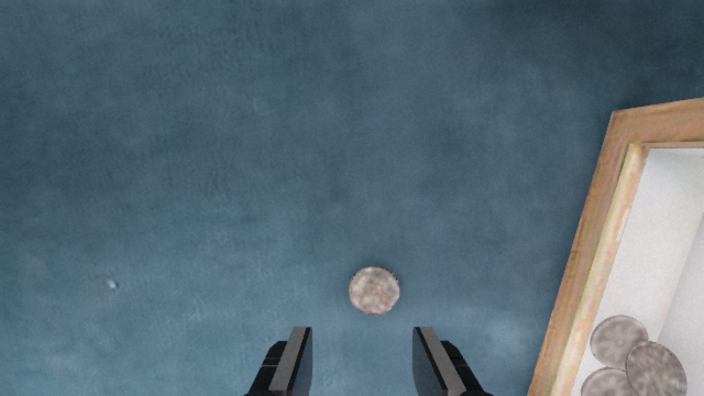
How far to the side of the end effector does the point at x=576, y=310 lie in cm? 10 centimeters right
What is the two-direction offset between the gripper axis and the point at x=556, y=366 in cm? 9 centimeters right / 2 centimeters down
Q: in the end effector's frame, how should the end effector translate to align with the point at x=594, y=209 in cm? 10 centimeters right / 5 centimeters up
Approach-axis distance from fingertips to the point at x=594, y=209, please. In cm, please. 3 centimeters
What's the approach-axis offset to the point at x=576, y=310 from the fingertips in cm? 2 centimeters
